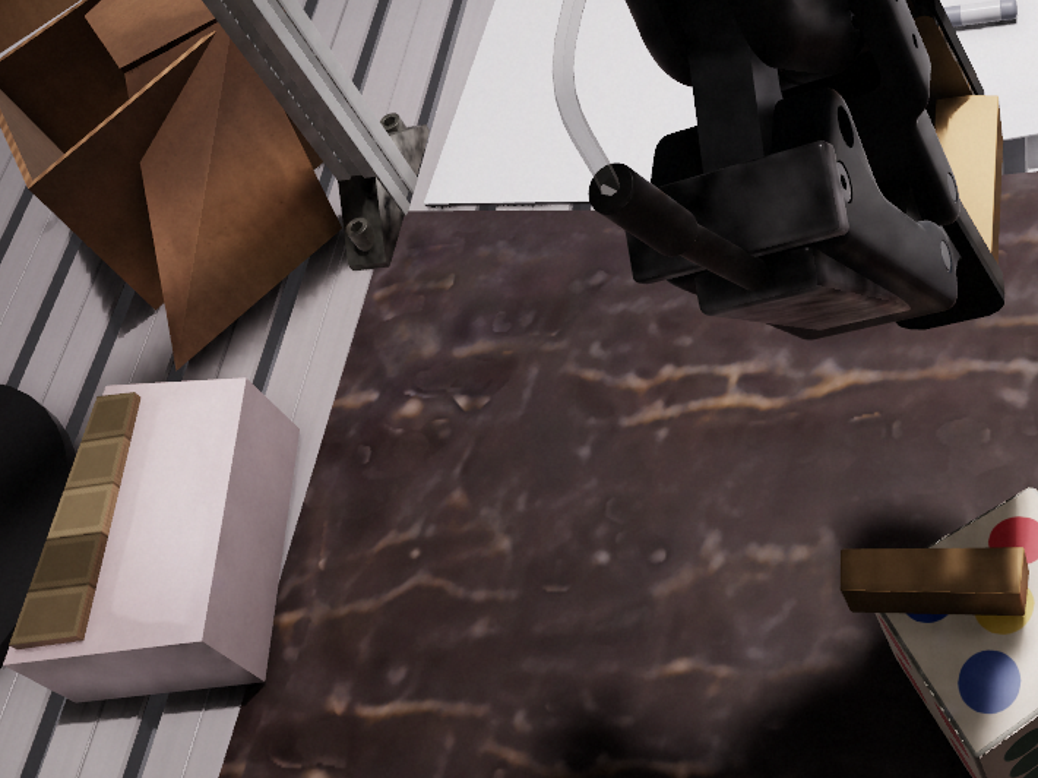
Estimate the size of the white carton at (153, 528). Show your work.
Actual size ≈ 11.5 cm
Opposite edges: (131, 695), (174, 381)
Size in the image = √((174 - 131)² + (695 - 381)²) = 317 px
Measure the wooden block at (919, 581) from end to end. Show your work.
Actual size ≈ 4.7 cm
Opposite edges: (840, 581), (1027, 581)
Size in the image = 1027 - 840 = 187 px
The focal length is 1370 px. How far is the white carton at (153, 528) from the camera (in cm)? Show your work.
Distance from the camera = focal length × actual size / size in the image = 1370 × 11.5 / 317 = 49.7 cm
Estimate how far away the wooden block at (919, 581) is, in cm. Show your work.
Distance from the camera = focal length × actual size / size in the image = 1370 × 4.7 / 187 = 34.4 cm
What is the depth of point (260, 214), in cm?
57.6
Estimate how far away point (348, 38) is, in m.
0.671
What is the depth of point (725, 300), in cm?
18.3
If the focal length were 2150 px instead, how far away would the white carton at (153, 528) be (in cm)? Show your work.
Distance from the camera = focal length × actual size / size in the image = 2150 × 11.5 / 317 = 78.0 cm
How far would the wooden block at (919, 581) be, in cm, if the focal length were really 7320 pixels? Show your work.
Distance from the camera = focal length × actual size / size in the image = 7320 × 4.7 / 187 = 184.0 cm
